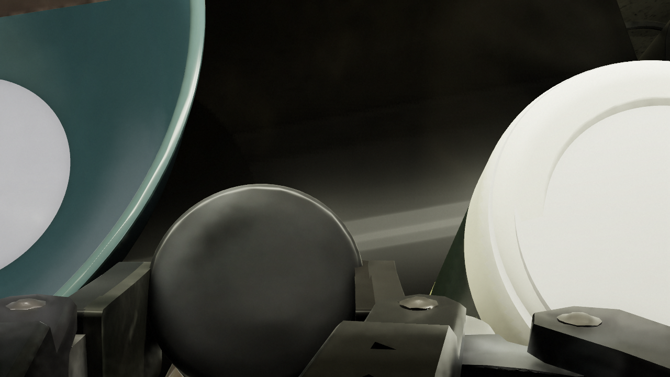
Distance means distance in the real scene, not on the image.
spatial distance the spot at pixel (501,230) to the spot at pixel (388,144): 9.6 inches
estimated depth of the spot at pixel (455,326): 3.4 inches
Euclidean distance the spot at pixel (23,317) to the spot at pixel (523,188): 4.1 inches
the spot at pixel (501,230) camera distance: 6.3 inches
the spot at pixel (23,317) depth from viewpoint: 3.6 inches
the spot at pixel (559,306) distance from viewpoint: 6.0 inches
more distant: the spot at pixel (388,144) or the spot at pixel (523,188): the spot at pixel (388,144)
